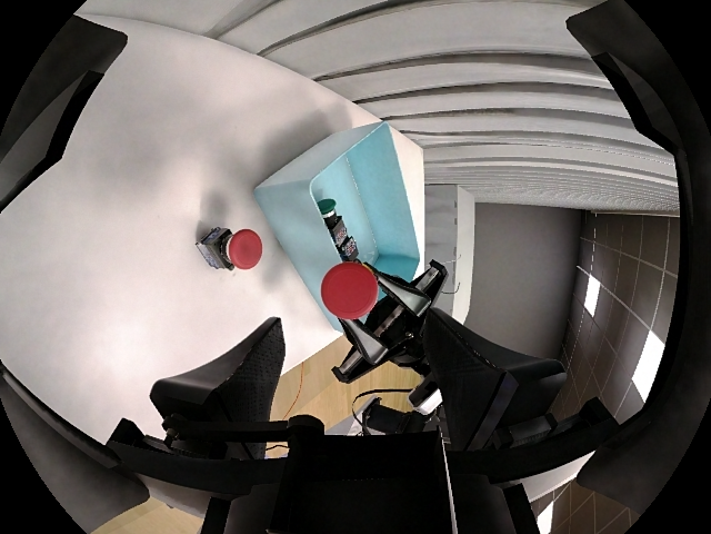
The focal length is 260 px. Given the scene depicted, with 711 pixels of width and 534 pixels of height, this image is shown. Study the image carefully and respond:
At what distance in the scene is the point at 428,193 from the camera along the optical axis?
5.580 ft

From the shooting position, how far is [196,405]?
0.051 metres

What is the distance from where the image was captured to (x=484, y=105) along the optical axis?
422 mm

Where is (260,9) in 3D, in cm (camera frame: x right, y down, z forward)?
(-10.0, -27.1, 16.6)

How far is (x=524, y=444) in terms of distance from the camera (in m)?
0.054

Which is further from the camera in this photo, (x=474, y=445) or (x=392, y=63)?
(x=392, y=63)

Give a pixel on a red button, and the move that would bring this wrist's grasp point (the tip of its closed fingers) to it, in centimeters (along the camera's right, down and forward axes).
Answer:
(223, 244), offset (-12.5, -5.0, 10.0)

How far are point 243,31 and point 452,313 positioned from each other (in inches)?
73.48

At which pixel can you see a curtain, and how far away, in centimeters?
(432, 91), 40.6 centimeters

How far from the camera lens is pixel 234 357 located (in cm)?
8.0

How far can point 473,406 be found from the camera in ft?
0.226

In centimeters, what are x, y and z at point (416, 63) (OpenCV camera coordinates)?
(8.9, -29.8, 29.6)

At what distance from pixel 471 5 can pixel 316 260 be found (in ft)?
1.162

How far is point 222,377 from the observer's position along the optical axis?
66 mm

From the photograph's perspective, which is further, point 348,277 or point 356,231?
point 356,231

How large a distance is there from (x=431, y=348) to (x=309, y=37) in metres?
0.355

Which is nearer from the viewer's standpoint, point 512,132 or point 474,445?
point 474,445

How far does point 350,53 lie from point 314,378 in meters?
1.718

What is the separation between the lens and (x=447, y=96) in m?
0.395
